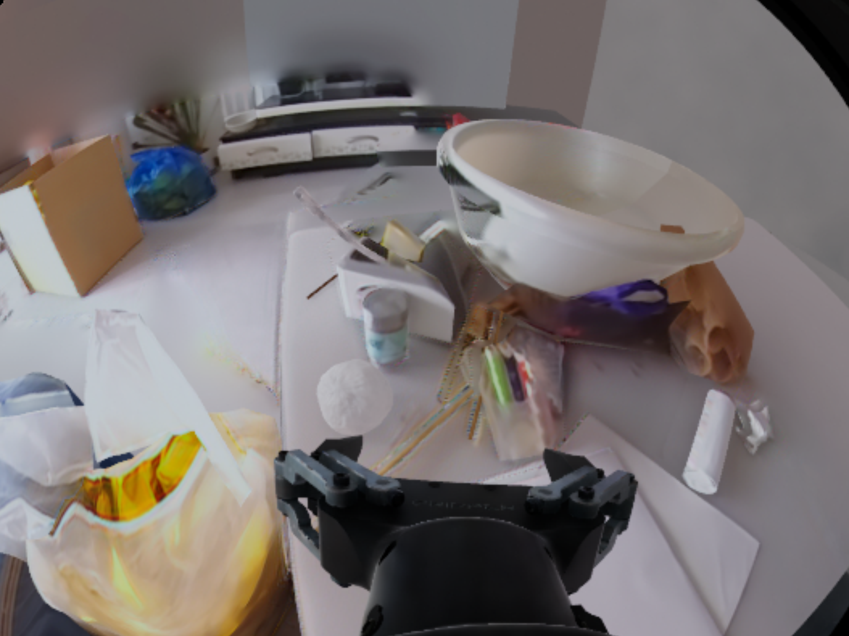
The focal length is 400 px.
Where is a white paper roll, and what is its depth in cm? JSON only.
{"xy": [703, 459], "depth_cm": 33.6}
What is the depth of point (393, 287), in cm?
40.4
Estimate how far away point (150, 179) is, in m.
1.326
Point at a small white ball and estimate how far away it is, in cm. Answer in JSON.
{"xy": [356, 411], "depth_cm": 32.4}
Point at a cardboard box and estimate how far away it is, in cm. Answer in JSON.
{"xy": [68, 240], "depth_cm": 99.6}
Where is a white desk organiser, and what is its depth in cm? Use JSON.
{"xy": [432, 319], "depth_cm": 42.0}
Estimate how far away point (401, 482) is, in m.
0.138
